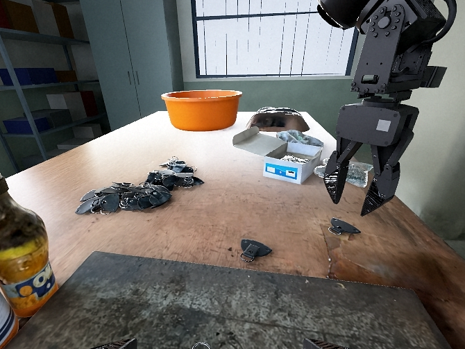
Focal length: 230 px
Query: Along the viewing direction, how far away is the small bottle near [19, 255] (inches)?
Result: 9.3 in
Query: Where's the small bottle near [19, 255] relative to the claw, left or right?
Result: left
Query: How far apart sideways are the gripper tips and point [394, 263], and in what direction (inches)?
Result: 10.1 in right
